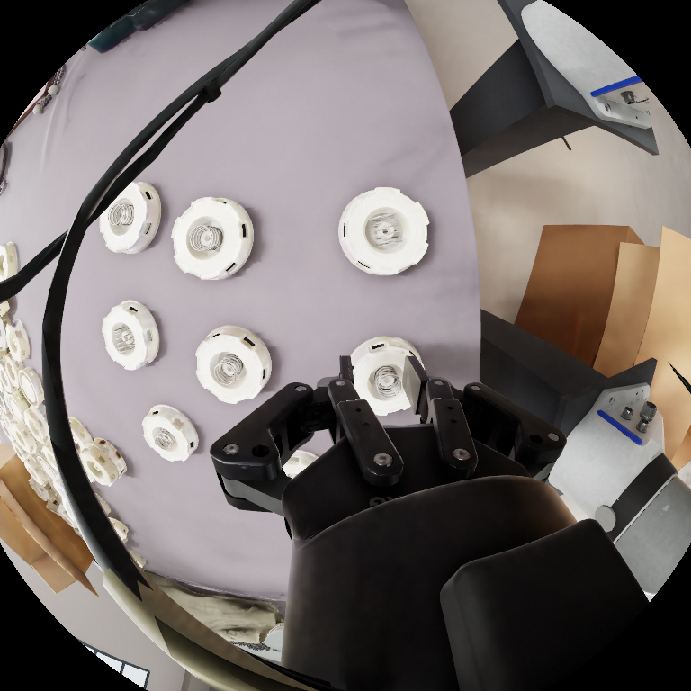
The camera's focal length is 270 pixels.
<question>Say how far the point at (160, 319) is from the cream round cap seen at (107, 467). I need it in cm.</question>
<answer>Around 23.0 cm</answer>
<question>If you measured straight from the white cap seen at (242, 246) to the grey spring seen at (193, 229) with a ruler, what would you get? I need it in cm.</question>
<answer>Around 3.9 cm</answer>
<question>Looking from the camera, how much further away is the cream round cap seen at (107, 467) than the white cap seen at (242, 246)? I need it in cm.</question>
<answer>Around 5.9 cm</answer>
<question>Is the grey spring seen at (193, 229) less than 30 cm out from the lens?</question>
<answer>Yep</answer>
